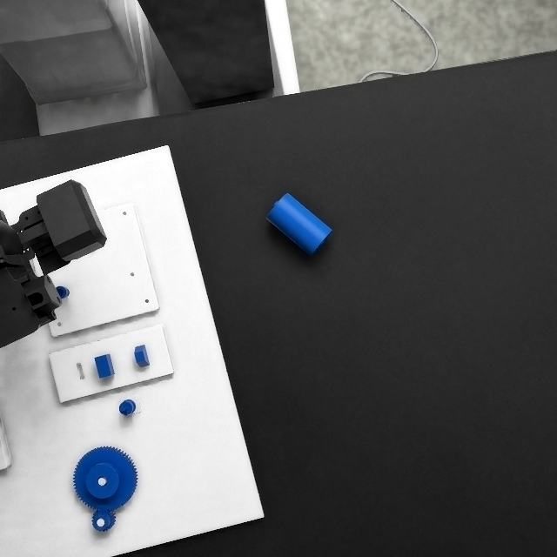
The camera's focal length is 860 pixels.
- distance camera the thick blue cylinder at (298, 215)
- 83.6 cm
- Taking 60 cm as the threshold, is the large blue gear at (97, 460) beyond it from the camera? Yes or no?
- yes
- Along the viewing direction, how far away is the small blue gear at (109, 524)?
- 84.2 cm
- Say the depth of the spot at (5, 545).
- 85.7 cm
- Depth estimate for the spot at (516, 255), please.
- 86.1 cm
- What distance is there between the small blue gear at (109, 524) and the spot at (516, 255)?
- 48.2 cm
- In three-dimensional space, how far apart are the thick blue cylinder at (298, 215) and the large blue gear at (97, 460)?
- 31.2 cm
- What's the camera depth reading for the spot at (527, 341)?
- 85.8 cm
